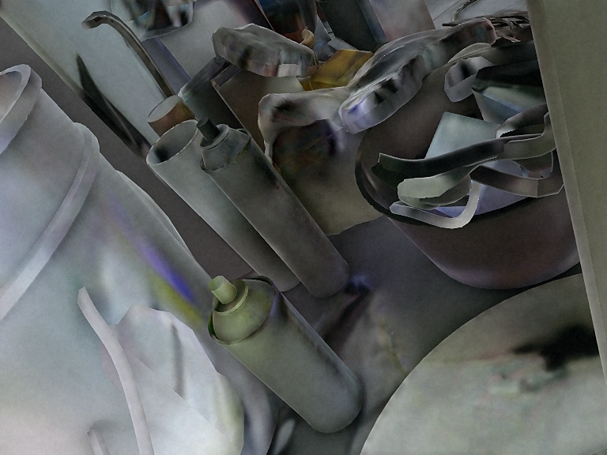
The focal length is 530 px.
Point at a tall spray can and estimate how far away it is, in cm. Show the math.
Location: (277, 324)
Opposite edges: (256, 376), (308, 323)
Size in pixels = √((308 - 256)² + (376 - 323)²) = 74 px
Real size ≈ 5.9 cm
Distance from the camera = focal length · real size / size in pixels = 530 · 5.9 / 74 = 42.3 cm
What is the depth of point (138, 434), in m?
0.327
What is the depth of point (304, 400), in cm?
44.7
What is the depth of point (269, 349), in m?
0.402
